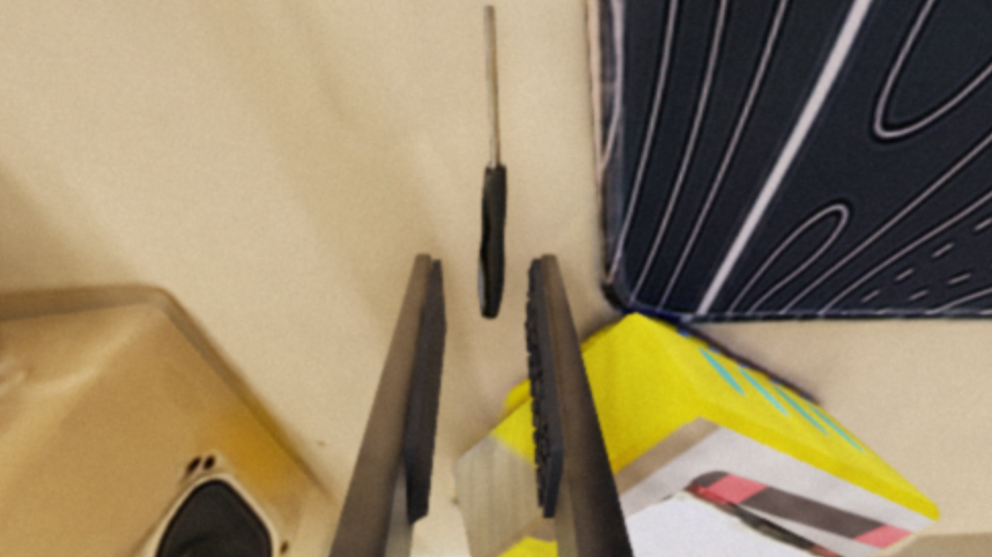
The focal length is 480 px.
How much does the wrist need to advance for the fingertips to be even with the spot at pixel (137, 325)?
~10 millimetres
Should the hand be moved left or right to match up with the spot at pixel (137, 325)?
left
